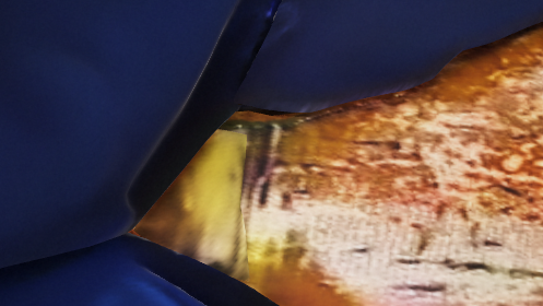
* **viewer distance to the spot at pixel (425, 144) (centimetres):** 57.8
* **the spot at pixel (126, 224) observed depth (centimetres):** 50.9
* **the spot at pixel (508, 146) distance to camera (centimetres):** 57.9
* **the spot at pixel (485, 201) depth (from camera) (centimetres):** 55.9
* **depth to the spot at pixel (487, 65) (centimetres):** 61.0
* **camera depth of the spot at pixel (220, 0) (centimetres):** 55.7
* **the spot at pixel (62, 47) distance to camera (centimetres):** 49.5
